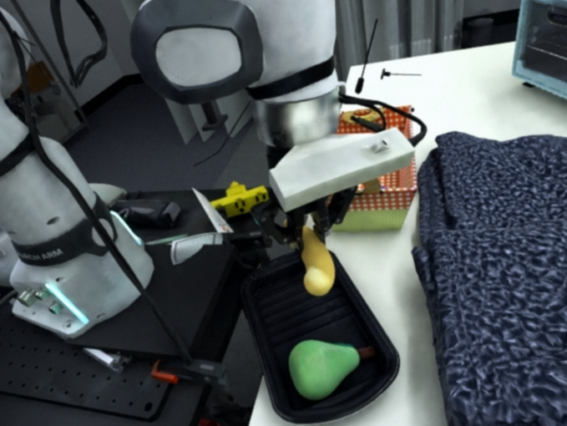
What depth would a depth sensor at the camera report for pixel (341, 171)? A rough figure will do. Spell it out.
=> Thirty-three centimetres
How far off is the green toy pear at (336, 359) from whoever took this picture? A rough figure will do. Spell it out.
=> Forty-two centimetres
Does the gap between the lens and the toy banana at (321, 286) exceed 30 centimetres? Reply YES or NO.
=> YES
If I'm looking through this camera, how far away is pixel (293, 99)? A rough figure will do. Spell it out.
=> Thirty-four centimetres
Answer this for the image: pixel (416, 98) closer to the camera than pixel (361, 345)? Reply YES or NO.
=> NO
